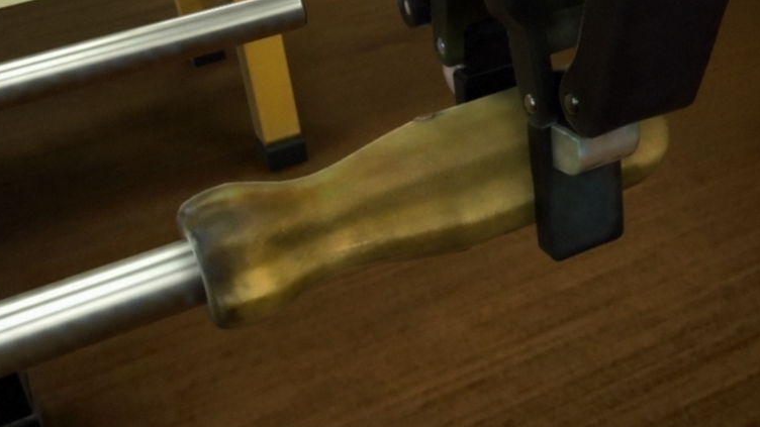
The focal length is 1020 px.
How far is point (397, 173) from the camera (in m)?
0.238
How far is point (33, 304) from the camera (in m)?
0.217
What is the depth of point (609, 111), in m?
0.205
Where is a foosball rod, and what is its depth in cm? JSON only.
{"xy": [384, 206], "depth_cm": 23.6}
